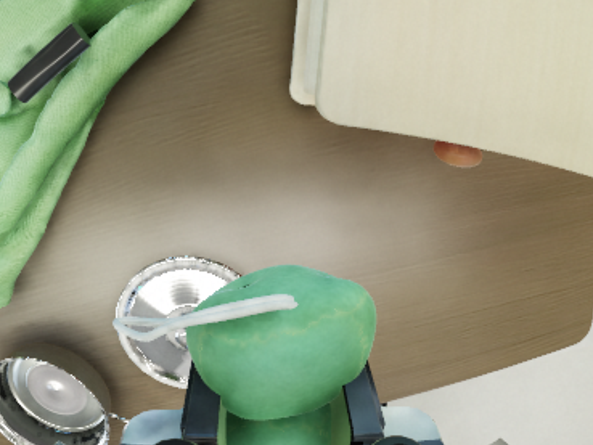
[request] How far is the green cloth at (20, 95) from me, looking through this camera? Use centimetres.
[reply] approximately 18.7 cm
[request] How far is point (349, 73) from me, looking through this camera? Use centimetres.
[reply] approximately 12.6 cm
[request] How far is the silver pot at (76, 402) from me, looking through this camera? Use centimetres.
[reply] approximately 27.8 cm
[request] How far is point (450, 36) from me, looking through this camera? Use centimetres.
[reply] approximately 12.4 cm
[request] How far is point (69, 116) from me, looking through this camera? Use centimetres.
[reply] approximately 20.5 cm
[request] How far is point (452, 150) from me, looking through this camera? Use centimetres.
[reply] approximately 18.4 cm
